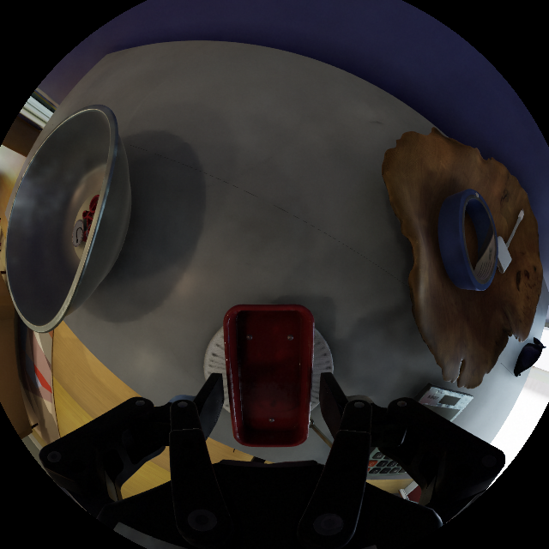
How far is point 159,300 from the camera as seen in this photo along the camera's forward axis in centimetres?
15.8

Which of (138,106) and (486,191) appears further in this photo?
(138,106)

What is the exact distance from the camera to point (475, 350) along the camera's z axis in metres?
0.12

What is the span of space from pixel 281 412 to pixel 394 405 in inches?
3.33

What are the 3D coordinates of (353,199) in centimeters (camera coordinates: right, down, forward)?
(6.7, -6.4, 16.0)

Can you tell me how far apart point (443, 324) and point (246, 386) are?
150mm

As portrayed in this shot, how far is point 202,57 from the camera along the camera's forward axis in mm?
163

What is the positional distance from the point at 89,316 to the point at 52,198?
14.7cm

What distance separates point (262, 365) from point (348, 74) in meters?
0.33

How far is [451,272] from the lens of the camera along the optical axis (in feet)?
0.44

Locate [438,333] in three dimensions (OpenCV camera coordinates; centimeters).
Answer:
(11.6, 4.2, 11.1)

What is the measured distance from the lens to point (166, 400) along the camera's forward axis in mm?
156

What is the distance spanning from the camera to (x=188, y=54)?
0.16 meters

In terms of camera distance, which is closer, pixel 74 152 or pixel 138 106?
pixel 74 152

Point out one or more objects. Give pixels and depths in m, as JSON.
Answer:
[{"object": "red cart", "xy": [265, 331], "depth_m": 0.124}, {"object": "wooden tray", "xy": [410, 165], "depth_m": 0.121}, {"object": "steel bowl", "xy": [42, 239], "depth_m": 0.128}, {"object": "white cable adapter", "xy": [501, 266], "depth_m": 0.141}]

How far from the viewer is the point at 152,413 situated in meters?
0.06

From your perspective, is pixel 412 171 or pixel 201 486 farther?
pixel 412 171

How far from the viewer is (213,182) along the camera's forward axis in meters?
0.16
